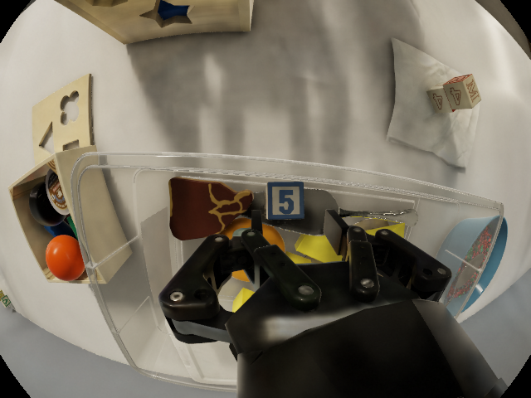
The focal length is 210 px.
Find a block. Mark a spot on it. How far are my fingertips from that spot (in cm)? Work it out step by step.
Where the fingertips would meet: at (292, 220), depth: about 17.3 cm
Block: at (285, 202), depth: about 16.8 cm
Forward = object depth - fingertip depth = 16.8 - 17.3 = -0.5 cm
Right of the fingertips: about -0.6 cm
Down from the fingertips: about -1.4 cm
Straight-line distance = sqrt(forward^2 + right^2 + down^2) = sqrt((-0.5)^2 + (-0.6)^2 + (-1.4)^2) = 1.6 cm
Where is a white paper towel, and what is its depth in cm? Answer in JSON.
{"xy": [415, 69], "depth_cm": 16.8}
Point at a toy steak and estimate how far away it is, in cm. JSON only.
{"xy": [207, 208], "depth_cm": 18.6}
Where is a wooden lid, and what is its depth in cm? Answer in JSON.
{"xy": [80, 132], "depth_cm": 16.8}
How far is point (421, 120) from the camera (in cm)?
18.6
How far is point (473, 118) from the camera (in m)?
0.183
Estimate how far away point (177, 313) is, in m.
0.066
